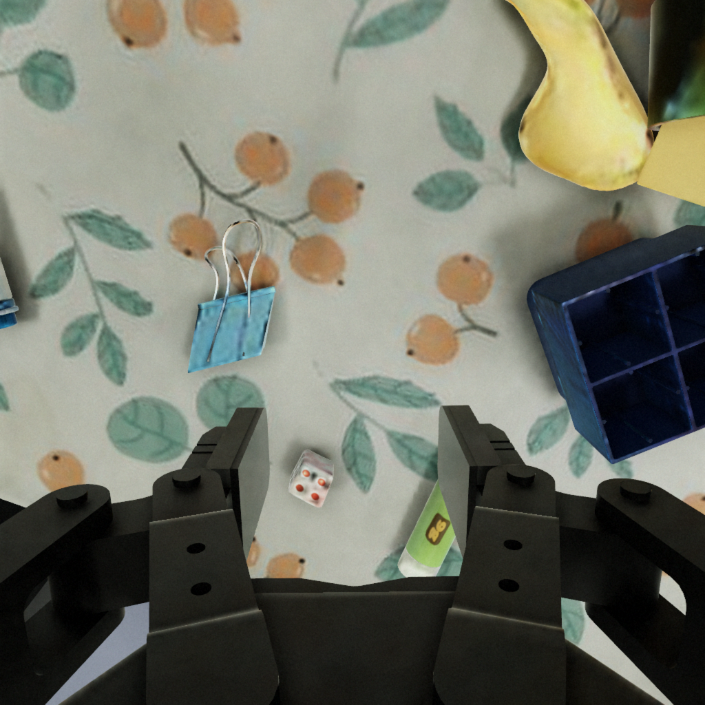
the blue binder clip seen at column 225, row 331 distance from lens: 254 mm
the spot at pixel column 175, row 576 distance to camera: 77 mm
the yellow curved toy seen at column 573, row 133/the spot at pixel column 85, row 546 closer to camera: the spot at pixel column 85, row 546
